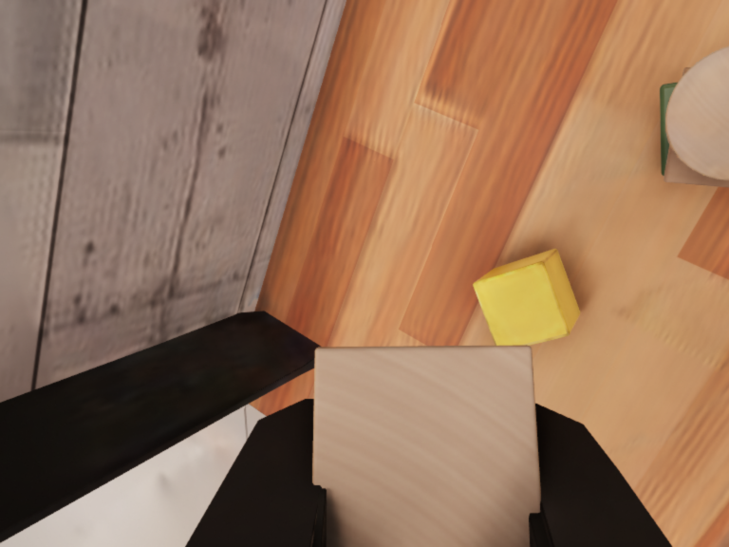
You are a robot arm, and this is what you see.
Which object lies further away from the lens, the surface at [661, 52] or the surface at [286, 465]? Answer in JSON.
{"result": "surface at [661, 52]"}
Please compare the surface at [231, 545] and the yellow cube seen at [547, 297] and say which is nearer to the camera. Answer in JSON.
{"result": "surface at [231, 545]"}
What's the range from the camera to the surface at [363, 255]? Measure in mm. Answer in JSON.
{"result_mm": 267}
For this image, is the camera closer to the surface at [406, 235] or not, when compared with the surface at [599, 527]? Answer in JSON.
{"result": false}
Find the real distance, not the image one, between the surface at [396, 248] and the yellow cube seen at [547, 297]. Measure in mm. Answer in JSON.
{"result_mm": 80}
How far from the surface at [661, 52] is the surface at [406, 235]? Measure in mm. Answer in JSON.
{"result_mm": 121}
